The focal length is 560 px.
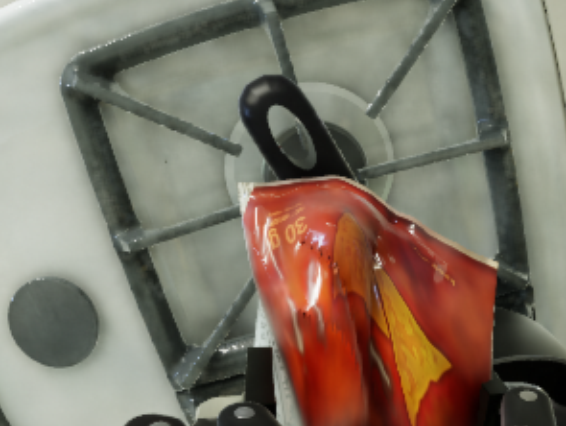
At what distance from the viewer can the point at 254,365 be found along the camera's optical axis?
14.6 centimetres

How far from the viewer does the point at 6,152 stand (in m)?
0.328

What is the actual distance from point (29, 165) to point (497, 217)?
311 millimetres

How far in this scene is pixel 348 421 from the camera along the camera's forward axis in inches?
5.31

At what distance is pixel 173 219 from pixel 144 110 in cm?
9.4

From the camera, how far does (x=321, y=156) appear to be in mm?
195

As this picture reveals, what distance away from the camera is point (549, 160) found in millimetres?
355

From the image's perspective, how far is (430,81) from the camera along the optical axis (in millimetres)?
366

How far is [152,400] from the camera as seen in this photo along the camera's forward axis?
373 millimetres

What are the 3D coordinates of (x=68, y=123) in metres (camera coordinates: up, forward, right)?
(0.057, 0.327, -0.133)

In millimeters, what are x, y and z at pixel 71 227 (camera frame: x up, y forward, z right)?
(-8, 342, -136)

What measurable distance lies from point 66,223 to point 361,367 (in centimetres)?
26.4

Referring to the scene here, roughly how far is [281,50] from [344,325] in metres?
0.208

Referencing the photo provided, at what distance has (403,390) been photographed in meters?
0.131
